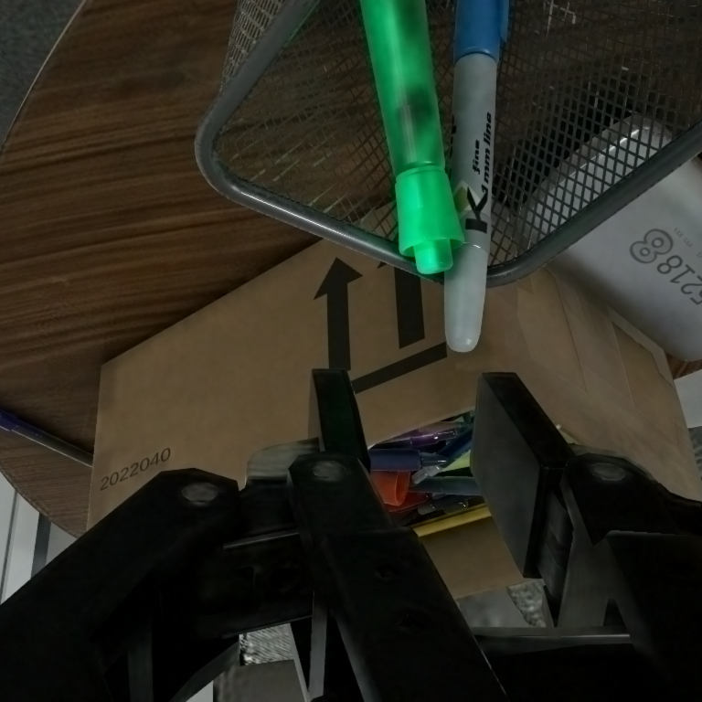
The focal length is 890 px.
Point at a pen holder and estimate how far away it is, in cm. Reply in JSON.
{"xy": [658, 168], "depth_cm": 20.3}
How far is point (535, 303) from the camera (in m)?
0.36
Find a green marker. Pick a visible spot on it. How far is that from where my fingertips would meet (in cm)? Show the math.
Where the fingertips would meet: pixel (408, 416), depth ≈ 17.3 cm
Green marker: pixel (388, 36), depth ≈ 22.5 cm
Ahead = object depth - fingertip depth = 22.5 - 17.3 = 5.2 cm
Right of the fingertips ≈ 0.3 cm
Down from the fingertips ≈ -9.3 cm
Distance = √(ahead² + right² + down²) = √(5.2² + 0.3² + (-9.3)²) = 10.7 cm
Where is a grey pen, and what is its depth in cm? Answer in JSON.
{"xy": [468, 285], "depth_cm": 22.4}
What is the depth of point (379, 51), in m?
0.23
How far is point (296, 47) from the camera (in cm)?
30.9
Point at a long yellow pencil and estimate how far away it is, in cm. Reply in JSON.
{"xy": [451, 518], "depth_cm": 50.0}
